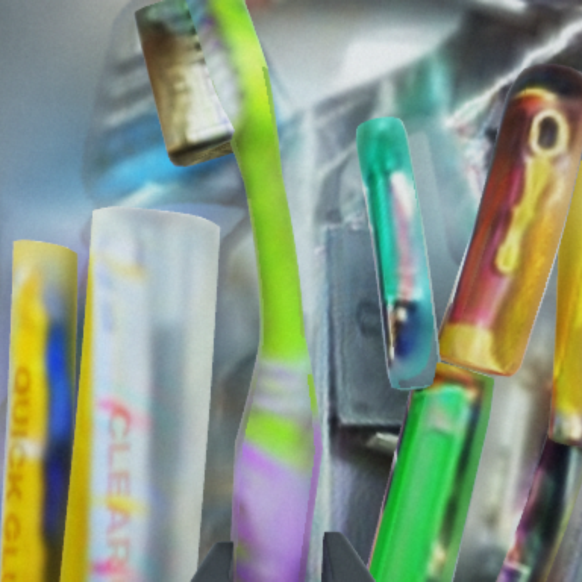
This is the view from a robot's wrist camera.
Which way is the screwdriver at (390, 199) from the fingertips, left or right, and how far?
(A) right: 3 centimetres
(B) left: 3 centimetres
A
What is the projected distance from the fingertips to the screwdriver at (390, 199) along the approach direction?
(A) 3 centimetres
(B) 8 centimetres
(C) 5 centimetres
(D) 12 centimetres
B
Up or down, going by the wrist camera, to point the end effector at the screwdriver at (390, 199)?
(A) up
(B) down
A
